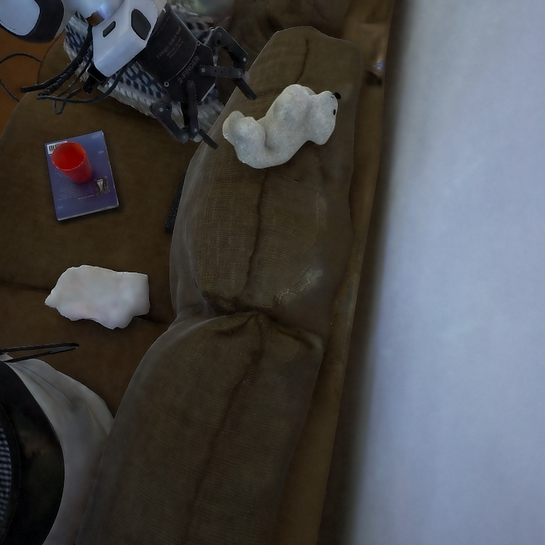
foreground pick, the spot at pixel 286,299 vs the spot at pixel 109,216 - The spot at pixel 286,299.
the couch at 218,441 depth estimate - 0.495 m.
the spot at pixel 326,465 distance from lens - 0.546 m.
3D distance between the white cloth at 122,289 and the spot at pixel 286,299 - 0.527 m.
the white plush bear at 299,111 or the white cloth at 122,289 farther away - The white cloth.
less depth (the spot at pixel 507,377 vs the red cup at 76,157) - The spot at pixel 507,377.
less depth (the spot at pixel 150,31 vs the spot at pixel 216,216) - The spot at pixel 150,31.
